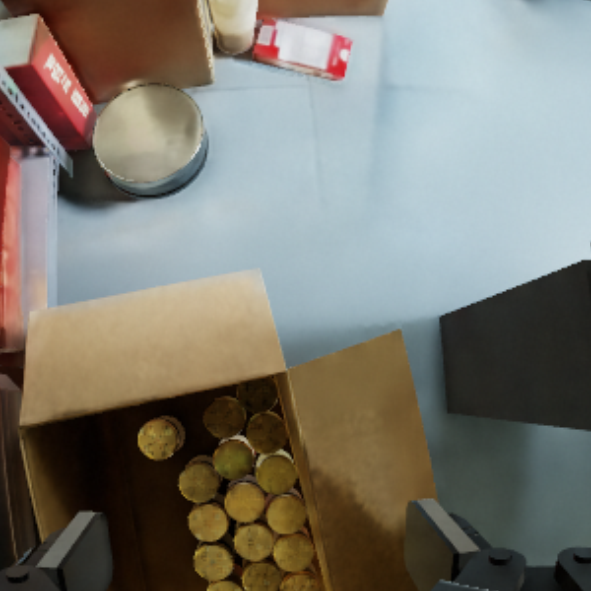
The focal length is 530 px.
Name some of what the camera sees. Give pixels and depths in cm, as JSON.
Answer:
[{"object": "brown carton", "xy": [95, 0], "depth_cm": 54.0}]

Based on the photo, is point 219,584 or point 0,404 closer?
point 0,404

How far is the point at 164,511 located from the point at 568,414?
0.526m

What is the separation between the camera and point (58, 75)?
0.597 metres

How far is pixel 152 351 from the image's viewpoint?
1.577 ft

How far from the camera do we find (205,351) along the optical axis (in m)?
0.481

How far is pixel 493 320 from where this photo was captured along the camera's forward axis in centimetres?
57.2

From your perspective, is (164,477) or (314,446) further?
(164,477)

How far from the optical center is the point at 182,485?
1.976 ft

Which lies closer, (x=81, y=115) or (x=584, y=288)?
(x=584, y=288)

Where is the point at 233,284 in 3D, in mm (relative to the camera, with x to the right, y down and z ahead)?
(-61, -11, 520)

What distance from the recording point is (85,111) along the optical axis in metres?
0.715

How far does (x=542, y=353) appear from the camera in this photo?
465 millimetres

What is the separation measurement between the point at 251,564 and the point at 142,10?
0.707 metres

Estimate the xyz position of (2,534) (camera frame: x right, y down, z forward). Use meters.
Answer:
(-0.300, 0.241, 0.444)

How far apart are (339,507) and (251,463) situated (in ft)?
0.586

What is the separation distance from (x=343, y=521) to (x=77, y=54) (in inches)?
26.21

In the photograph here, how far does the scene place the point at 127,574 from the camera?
58.8 centimetres
